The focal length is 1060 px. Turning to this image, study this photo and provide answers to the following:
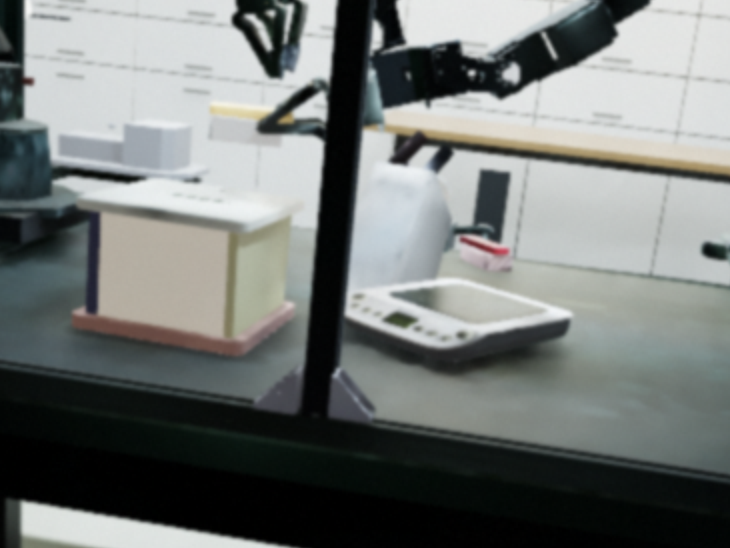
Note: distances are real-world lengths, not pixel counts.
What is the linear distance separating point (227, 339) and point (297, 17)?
1.405 feet

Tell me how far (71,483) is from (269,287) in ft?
0.856

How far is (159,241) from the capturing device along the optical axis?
0.861m

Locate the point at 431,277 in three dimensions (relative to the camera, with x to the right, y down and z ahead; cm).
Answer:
(7.2, 0.4, 115.8)

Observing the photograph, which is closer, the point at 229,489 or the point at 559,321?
the point at 229,489

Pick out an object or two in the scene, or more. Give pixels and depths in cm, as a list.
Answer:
- white kitchen scale (441, 321): 91.2 cm
- box (215, 301): 85.8 cm

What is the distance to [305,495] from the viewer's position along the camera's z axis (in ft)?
2.375

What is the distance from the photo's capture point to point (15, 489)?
76.2 centimetres

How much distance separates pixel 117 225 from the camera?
2.850 feet

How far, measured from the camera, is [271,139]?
94.8cm

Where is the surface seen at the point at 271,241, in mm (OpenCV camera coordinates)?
(-81, -28, 921)

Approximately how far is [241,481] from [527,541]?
7.90 inches

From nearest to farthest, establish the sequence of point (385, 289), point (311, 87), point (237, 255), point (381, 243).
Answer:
point (237, 255) → point (311, 87) → point (385, 289) → point (381, 243)

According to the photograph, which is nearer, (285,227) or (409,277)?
(285,227)

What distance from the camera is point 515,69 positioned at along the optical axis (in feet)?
3.070

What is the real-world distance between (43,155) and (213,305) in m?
0.394

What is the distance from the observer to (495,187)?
241.1 cm

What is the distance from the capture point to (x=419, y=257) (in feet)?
3.687
